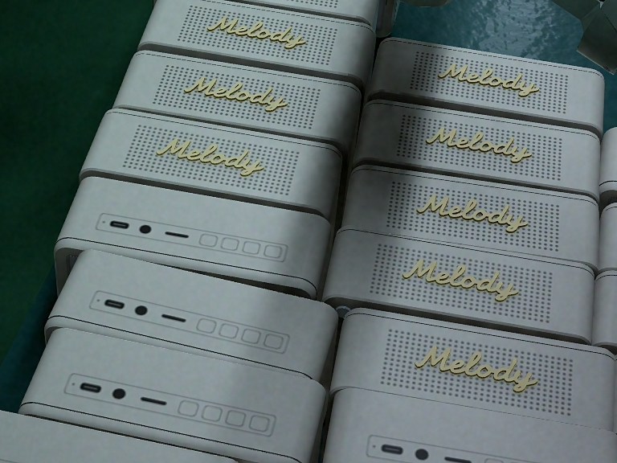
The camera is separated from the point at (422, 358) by 70.8 centimeters.
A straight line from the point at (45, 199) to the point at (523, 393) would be 38.7 centimeters long.
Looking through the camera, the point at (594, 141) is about 82.9 centimeters away.
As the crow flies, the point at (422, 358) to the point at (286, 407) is 7.5 centimeters.
